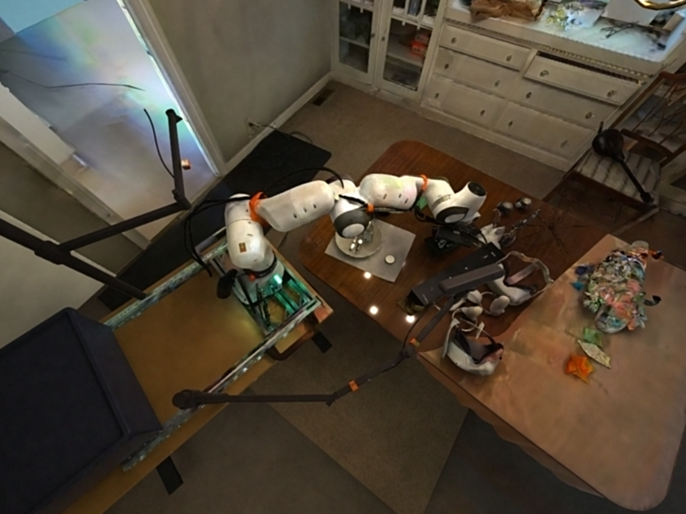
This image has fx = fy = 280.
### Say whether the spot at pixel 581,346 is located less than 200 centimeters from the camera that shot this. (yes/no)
yes

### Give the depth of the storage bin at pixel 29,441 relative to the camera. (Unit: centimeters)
70.3 centimeters

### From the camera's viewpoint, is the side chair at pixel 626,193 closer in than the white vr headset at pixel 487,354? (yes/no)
no

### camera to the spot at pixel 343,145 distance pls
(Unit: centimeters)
275.8 centimeters

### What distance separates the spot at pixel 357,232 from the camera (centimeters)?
83.1 centimeters

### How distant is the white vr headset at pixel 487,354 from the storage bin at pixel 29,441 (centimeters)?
141.9 centimeters

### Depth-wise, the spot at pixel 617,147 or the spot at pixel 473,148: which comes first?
the spot at pixel 617,147

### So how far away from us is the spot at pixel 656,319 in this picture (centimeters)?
118.2 centimeters

